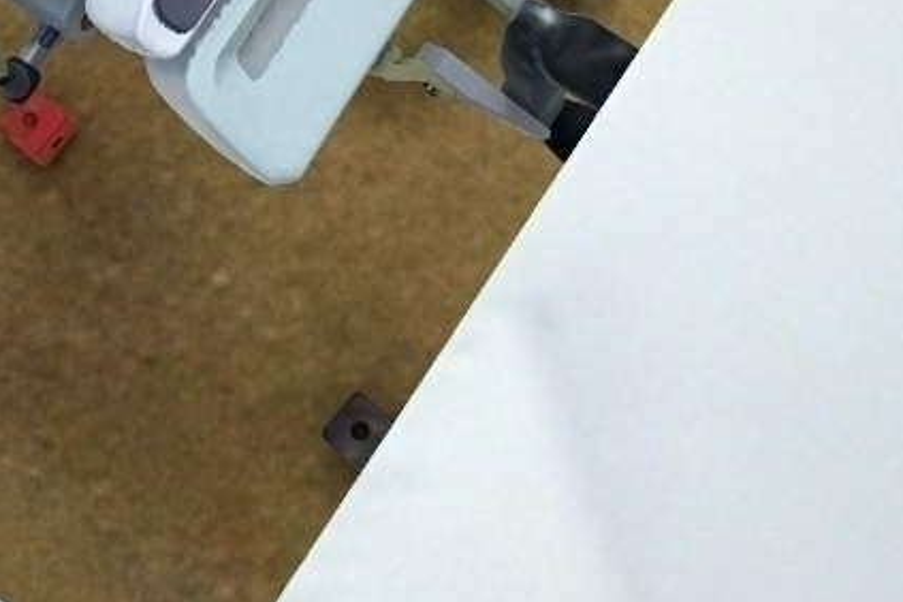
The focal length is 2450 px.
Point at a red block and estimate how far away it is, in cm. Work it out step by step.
Location: (33, 120)
Edge pixels: (17, 147), (55, 102)
Apparent size = sqrt((55 - 17)^2 + (147 - 102)^2) = 59 px
Real size ≈ 3.5 cm
Distance from the camera = focal length * real size / apparent size = 2450 * 3.5 / 59 = 145.3 cm
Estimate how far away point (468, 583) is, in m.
0.82
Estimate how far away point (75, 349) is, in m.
1.48
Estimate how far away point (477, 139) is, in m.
1.46
